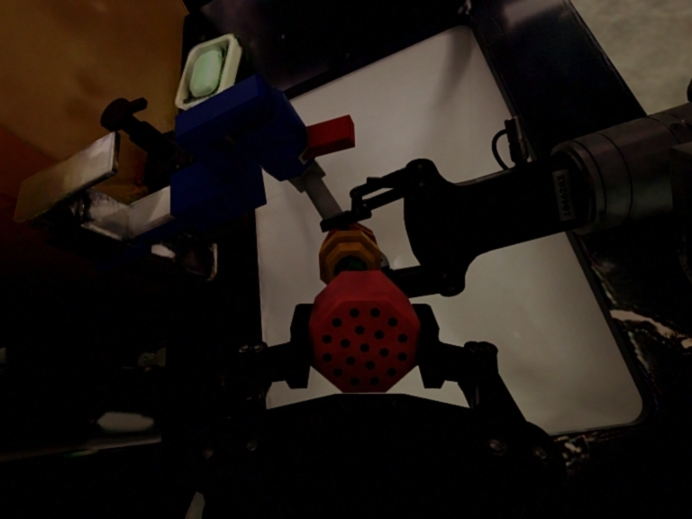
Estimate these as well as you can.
1. from the fingertips, is the blue attachment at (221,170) under 40 centimeters away
Yes
2. from the fingertips, is the tap at (56,186) under 20 centimeters away
No
